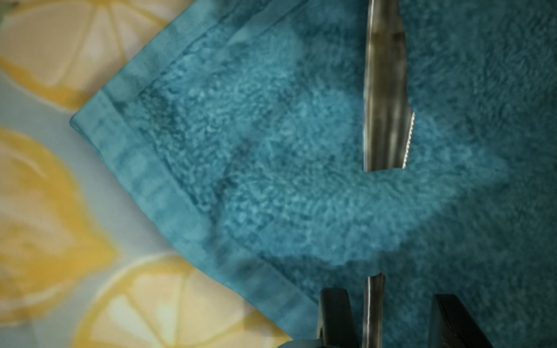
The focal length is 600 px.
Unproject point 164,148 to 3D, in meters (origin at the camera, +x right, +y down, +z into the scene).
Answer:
(-0.033, -0.008, 0.176)

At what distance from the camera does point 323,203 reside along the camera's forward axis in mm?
172

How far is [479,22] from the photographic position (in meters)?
0.156

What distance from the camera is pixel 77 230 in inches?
7.41

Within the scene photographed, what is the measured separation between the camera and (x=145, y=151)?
175mm

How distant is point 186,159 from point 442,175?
0.075 meters

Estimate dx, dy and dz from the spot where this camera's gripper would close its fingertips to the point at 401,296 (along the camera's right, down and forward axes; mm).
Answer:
(8, -4, 15)

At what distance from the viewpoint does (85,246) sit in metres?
0.189

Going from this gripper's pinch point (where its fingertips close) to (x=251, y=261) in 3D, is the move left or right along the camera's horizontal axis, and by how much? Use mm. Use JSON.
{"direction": "left", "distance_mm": 38}

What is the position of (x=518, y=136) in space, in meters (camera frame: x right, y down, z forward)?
(0.070, -0.011, 0.176)

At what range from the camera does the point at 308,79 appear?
0.565 ft

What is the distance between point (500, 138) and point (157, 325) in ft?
0.400

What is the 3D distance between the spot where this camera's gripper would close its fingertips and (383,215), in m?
0.030

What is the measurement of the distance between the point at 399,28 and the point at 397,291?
7.8 cm

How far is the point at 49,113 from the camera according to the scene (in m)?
0.180

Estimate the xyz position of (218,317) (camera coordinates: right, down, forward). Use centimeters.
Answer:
(-2.0, 4.6, 19.4)

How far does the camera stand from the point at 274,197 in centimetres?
17.4

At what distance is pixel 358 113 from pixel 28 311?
0.403 ft

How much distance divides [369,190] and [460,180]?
27 millimetres

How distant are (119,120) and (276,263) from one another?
0.063 meters

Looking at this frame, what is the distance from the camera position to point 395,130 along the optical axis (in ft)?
0.564
